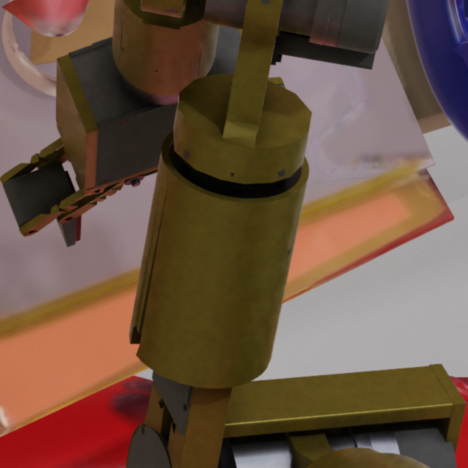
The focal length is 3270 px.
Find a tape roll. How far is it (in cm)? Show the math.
Location: (20, 58)
Opposite edges: (2, 26), (50, 94)
Apparent size = sqrt((50 - 2)^2 + (94 - 26)^2) = 83 px
Physical size: about 4.9 cm
Depth = focal length * physical size / apparent size = 3270 * 4.9 / 83 = 193.0 cm
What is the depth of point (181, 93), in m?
1.440
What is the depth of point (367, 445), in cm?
155.0
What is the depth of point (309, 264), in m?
1.861
